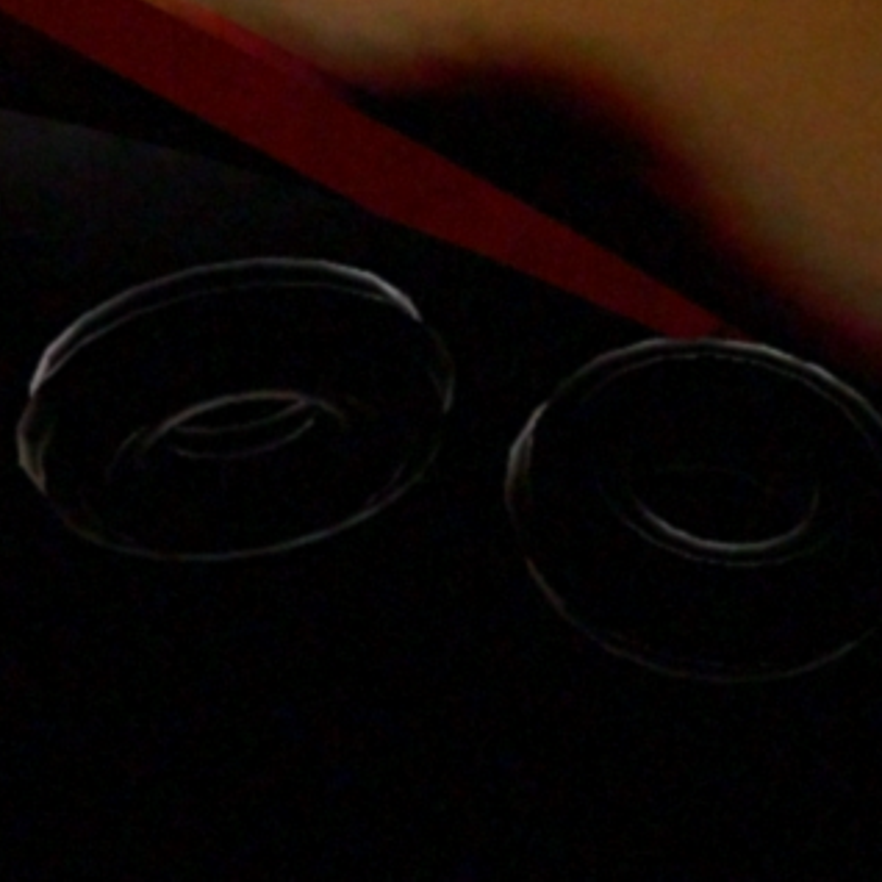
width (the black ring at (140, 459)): 5 centimeters
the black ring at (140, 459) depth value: 56 centimeters
